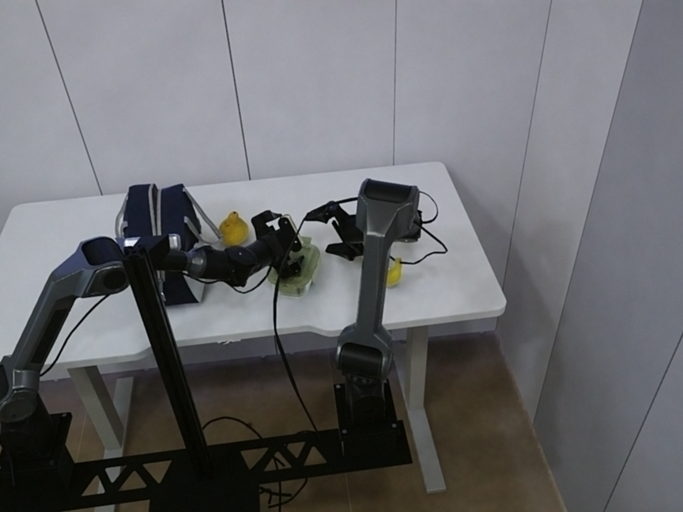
I need to know which is nearer the camera, the spot at (471,496) or the yellow pear at pixel (233,223).
(A) the spot at (471,496) (B) the yellow pear at pixel (233,223)
(B) the yellow pear at pixel (233,223)
hey which is further back, the spot at (421,242) or the spot at (351,346)
(A) the spot at (351,346) (B) the spot at (421,242)
(B) the spot at (421,242)
How much is the distance from the yellow pear at pixel (233,223) to the spot at (471,496)?
(A) 107 centimetres (B) 202 centimetres
(A) 107 centimetres
Is distance camera to the spot at (178,280) smaller than 310 centimetres?
(A) Yes (B) No
(A) Yes
What's the camera's distance to the spot at (88,423)?
(A) 215 centimetres (B) 106 centimetres (C) 52 centimetres (D) 436 centimetres
(A) 215 centimetres
